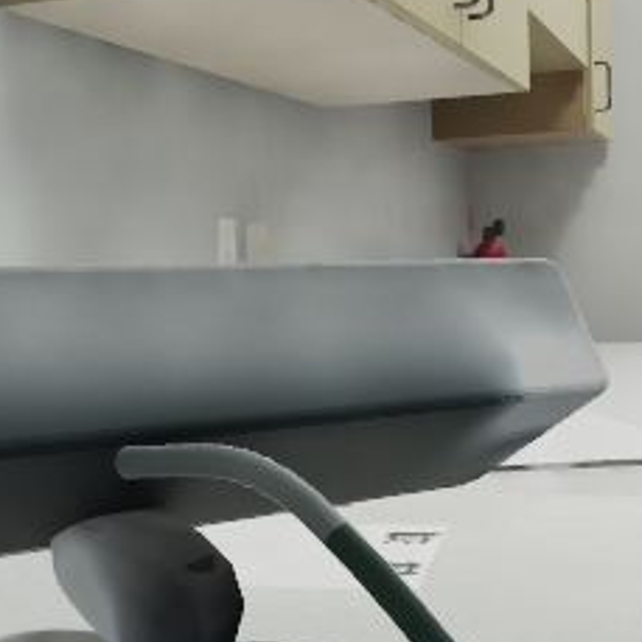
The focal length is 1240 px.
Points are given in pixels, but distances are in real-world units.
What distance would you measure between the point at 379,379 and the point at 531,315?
0.135 ft

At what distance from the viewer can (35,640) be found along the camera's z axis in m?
0.826

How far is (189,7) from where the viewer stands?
1.253 metres

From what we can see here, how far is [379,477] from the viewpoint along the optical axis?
0.230 m

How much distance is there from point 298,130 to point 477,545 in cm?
111.7

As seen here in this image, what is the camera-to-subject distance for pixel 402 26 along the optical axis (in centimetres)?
141.0

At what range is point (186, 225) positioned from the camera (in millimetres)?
1610

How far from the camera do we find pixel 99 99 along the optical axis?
4.604 ft

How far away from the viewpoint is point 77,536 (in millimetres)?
194

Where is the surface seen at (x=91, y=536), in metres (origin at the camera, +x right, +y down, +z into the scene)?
(-0.036, 0.034, 0.193)

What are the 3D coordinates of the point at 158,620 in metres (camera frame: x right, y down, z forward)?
(-0.024, 0.045, 0.185)

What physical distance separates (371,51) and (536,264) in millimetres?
1378

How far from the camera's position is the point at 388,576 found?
0.145m

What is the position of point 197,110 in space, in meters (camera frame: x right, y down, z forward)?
(-0.163, -0.277, 1.650)

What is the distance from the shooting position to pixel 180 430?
6.91 inches
